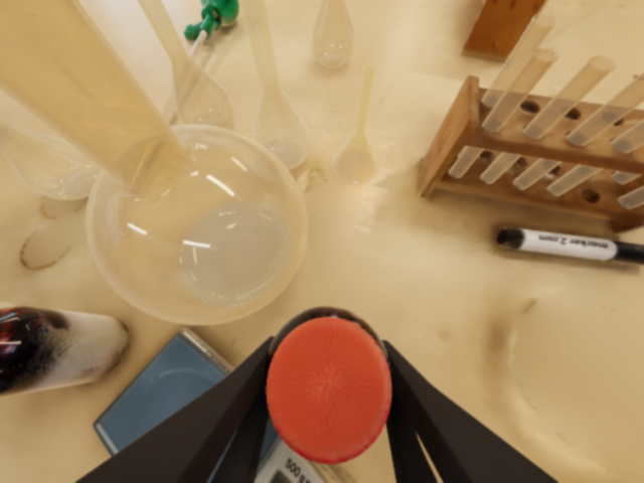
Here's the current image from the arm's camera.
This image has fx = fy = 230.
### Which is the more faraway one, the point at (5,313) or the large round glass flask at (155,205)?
The point at (5,313).

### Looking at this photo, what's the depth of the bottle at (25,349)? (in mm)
~121mm.

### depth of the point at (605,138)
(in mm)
~158mm.

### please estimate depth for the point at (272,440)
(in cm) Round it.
~15cm.

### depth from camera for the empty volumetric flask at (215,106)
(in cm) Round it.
~24cm.

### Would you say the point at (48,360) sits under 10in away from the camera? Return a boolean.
True

